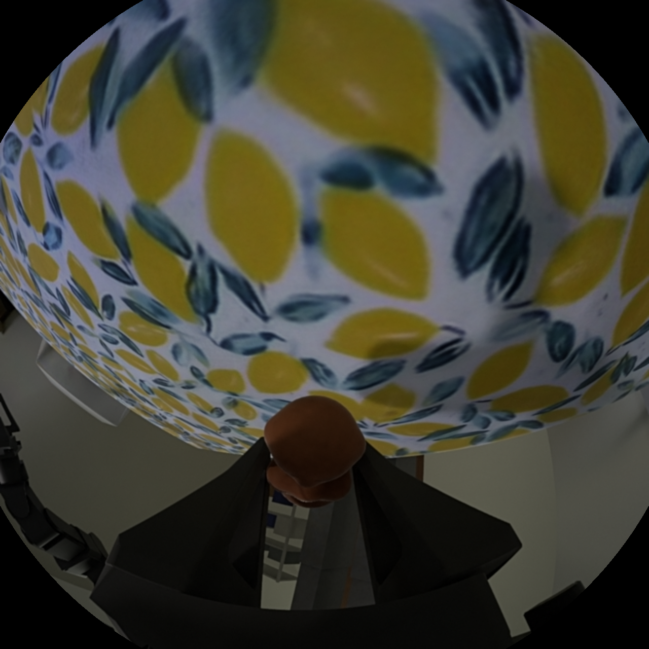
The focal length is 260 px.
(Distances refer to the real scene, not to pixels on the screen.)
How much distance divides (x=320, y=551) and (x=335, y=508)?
7.3cm

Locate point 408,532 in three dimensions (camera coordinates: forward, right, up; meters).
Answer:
(0.040, 0.018, -0.045)

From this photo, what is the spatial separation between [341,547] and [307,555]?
0.055m

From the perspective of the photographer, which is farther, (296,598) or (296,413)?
(296,598)

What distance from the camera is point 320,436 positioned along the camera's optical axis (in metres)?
0.066

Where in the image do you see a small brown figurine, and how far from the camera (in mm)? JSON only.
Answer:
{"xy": [302, 434], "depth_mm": 67}

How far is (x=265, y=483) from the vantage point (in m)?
0.084

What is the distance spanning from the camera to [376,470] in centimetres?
6.7

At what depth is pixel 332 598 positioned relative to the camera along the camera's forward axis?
8.87 inches

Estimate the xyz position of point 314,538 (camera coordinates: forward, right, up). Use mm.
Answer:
(285, -15, -314)

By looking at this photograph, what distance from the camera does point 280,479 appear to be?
83 mm

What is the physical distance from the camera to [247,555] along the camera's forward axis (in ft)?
0.198

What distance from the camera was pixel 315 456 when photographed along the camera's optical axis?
0.213 ft

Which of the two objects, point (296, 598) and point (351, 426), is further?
point (296, 598)

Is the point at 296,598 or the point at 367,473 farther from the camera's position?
the point at 296,598

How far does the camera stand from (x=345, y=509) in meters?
0.323

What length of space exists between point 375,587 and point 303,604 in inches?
13.61

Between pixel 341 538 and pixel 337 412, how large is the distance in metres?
0.370
